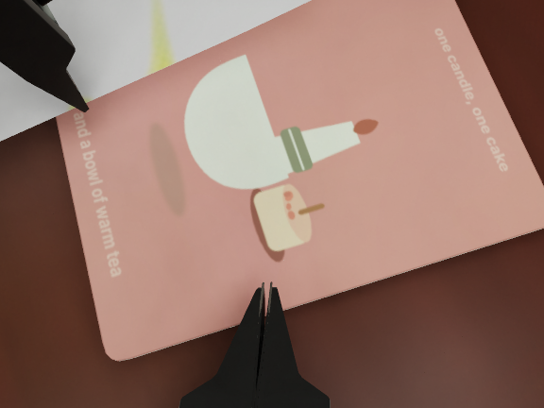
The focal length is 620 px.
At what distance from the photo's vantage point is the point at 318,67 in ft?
0.64

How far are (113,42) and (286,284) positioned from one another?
8.2 cm

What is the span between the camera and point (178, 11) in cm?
17.4

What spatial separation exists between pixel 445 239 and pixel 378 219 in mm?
20

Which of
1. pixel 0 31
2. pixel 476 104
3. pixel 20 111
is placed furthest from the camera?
pixel 476 104

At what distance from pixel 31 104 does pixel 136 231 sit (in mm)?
44

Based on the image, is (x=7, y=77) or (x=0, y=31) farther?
(x=7, y=77)

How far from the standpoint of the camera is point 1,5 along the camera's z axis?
11.6cm

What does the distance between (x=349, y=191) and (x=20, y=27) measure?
0.10 metres

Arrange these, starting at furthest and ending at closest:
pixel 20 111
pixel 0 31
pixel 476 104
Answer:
pixel 476 104
pixel 20 111
pixel 0 31

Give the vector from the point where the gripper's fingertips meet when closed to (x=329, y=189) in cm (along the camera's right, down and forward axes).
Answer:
(1.8, -2.1, 4.2)

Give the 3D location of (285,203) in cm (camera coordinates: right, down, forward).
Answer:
(0.4, 0.0, 18.2)

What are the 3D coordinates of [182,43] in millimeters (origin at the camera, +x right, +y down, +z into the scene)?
(-24, -44, 172)

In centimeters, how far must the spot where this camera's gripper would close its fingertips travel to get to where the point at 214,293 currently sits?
3.7

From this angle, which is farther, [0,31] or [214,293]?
[214,293]

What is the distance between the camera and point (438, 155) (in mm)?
185

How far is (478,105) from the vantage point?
0.623 ft

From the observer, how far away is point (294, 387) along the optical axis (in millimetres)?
107

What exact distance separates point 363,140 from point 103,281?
86 millimetres

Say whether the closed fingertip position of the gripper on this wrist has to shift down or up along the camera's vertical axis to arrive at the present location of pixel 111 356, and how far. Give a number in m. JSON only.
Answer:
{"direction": "down", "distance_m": 0.024}

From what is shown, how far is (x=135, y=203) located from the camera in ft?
0.60

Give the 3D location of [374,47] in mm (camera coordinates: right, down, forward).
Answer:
(33, -50, 198)

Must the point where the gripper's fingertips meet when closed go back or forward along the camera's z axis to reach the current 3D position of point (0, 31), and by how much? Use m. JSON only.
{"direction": "back", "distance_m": 0.019}

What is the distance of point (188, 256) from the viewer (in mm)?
178

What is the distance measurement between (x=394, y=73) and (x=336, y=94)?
0.02 meters

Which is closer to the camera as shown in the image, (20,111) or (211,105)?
(20,111)

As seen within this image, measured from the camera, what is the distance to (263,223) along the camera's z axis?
180 millimetres
